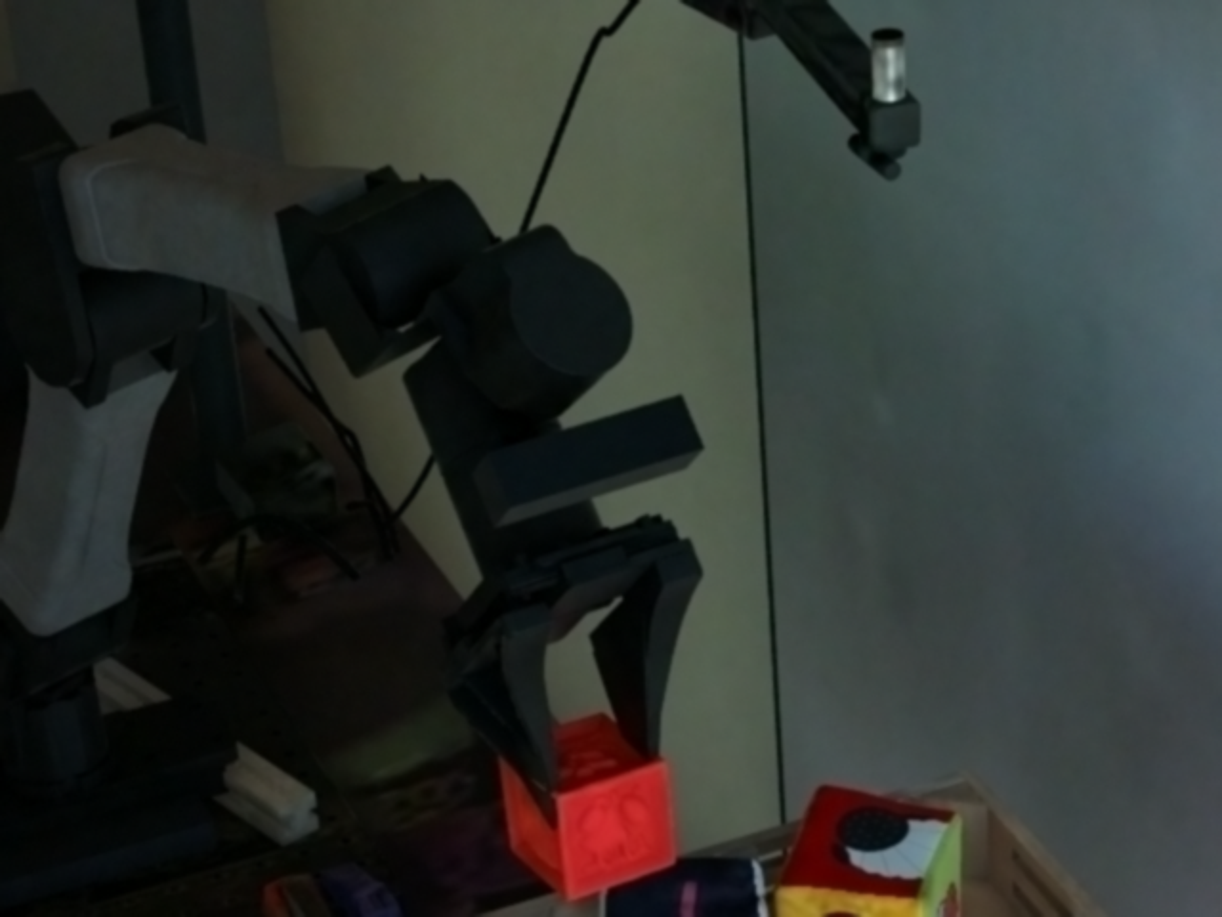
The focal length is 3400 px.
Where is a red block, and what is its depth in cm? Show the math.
Position in the image: (606, 805)
Edges: (560, 726), (616, 884)
Size in pixels = sqrt((616 - 560)^2 + (884 - 726)^2) = 168 px
Actual size: about 7.7 cm
Distance = focal length * actual size / size in pixels = 3400 * 7.7 / 168 = 155.8 cm
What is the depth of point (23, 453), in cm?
178.7
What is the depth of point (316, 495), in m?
2.277
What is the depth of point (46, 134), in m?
2.695
